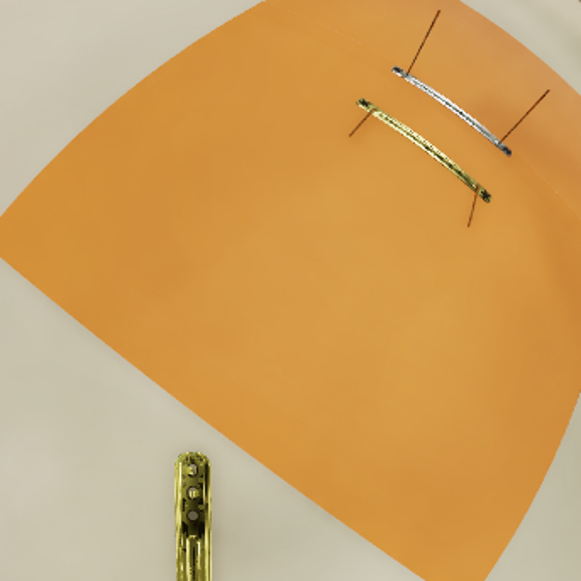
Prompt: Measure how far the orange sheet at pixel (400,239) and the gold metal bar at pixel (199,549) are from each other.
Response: The estimated distance from the gold metal bar at pixel (199,549) to the orange sheet at pixel (400,239) is 184 millimeters.

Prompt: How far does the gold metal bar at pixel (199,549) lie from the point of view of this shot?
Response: The camera sees the gold metal bar at pixel (199,549) at a depth of 139 millimeters.

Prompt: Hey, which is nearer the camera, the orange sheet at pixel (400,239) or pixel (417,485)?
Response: For the orange sheet at pixel (400,239) versus pixel (417,485), closer to the camera is pixel (417,485).

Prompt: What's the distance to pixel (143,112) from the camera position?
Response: The camera sees pixel (143,112) at a depth of 209 millimeters.

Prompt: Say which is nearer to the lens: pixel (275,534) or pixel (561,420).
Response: Between pixel (561,420) and pixel (275,534), the nearer to the camera turns out to be pixel (275,534).

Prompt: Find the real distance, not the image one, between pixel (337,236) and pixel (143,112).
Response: From pixel (337,236) to pixel (143,112) it is 136 millimeters.

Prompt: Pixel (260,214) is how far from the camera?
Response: From where the picture was taken, pixel (260,214) is about 197 millimeters away.

